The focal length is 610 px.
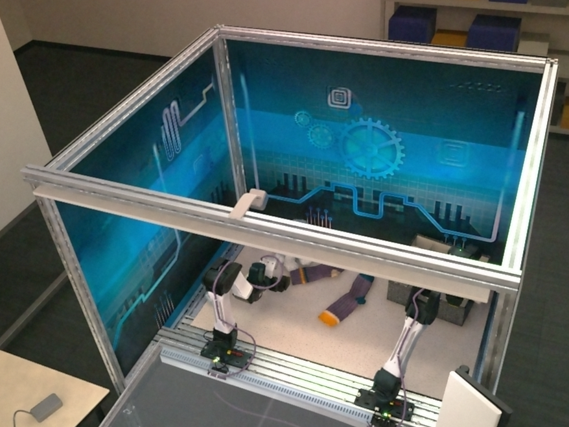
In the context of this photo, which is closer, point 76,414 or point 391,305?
point 76,414

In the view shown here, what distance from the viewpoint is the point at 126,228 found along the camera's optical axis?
210.0cm

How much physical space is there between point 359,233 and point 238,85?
84.2cm

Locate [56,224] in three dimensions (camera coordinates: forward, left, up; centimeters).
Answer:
(172.7, 64.7, -3.2)

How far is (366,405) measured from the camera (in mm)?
2097

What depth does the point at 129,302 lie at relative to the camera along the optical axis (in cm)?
220.1

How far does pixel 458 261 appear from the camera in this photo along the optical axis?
48.29 inches

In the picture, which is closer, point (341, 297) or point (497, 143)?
point (497, 143)

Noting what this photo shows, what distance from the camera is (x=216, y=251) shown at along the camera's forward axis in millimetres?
2783

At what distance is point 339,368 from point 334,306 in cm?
28.9

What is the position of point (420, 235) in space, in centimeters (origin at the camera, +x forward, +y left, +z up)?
(260.3, -58.1, -9.3)

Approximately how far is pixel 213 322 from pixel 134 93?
0.970 m

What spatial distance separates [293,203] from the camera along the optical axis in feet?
9.178

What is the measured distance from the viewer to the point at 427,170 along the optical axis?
94.79 inches

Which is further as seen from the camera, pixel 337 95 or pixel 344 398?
pixel 337 95

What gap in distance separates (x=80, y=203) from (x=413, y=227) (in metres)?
1.513

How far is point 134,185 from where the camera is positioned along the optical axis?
6.870ft

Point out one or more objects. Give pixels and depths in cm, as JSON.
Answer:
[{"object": "purple sock", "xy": [348, 301], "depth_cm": 246.1}]
